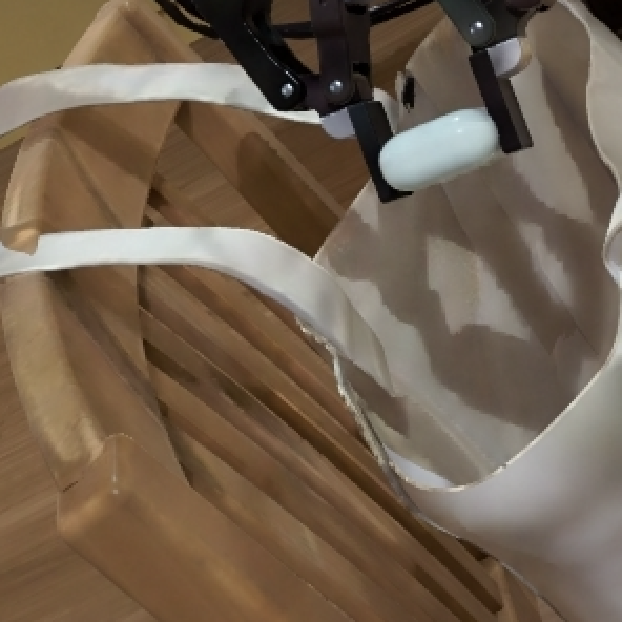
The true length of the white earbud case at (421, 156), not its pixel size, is 4 cm.
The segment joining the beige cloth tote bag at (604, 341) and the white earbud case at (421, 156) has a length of 31 cm.
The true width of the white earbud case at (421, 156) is 2 cm.
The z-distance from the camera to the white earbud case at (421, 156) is 52 cm.
